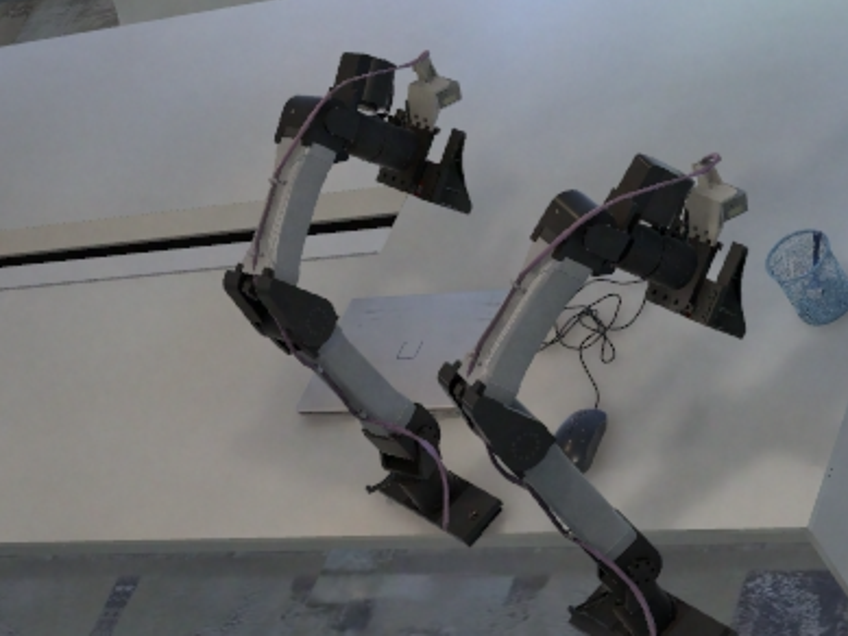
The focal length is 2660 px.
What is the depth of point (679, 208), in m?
2.952
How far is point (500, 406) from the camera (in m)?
2.929
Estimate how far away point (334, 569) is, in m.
5.279
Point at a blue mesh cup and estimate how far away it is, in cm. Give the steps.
Position in the image: (836, 288)
Edges: (784, 236), (839, 317)
Apparent size = √((839 - 784)² + (317 - 236)²) = 98 px
Physical size ≈ 12.7 cm
Depth = focal length · physical size / apparent size = 2660 · 12.7 / 98 = 344.7 cm
